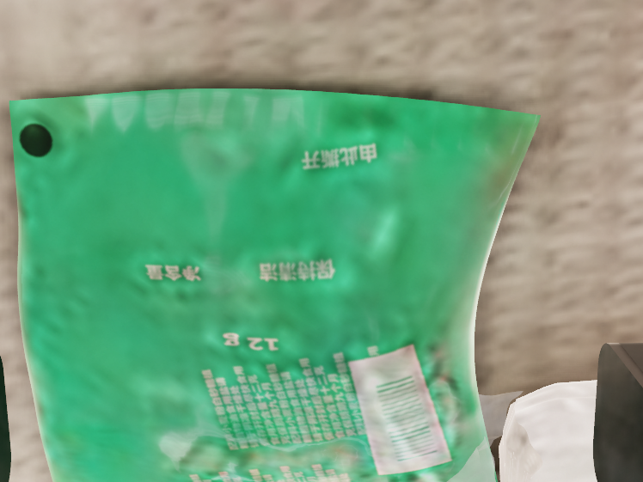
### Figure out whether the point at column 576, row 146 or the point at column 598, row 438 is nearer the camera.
the point at column 598, row 438

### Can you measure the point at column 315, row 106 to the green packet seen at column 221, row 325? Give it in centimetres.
roughly 3.9 cm

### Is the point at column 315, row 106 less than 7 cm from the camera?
nope

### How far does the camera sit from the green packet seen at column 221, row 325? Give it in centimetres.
roughly 16.8 cm

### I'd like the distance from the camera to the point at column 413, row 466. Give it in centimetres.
roughly 17.8 cm

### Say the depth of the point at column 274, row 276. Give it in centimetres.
roughly 16.4 cm

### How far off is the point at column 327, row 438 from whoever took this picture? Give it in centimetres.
roughly 17.3 cm

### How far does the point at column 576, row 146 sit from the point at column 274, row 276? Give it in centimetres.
roughly 5.8 cm

